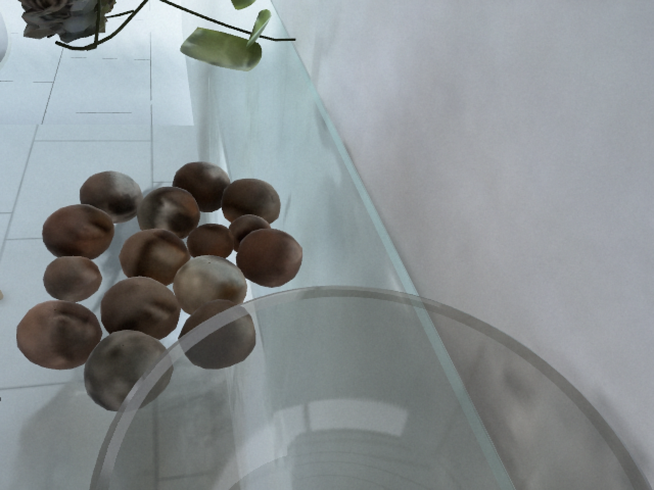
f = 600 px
Operator: Measure the small plant at pixel (85, 23) to the clay pebble at pixel (156, 302), straight line. No need to be exact.
Robot: 24 centimeters
Operator: How far from point (268, 195) is point (87, 333)? No need to be exact.
Robot: 9 centimeters
Operator: quick q: the clay pebble at pixel (156, 302) under 10 centimeters from the cam?
Robot: no
Operator: How far is point (107, 351) from point (250, 45)? No need to be exact.
Robot: 26 centimeters
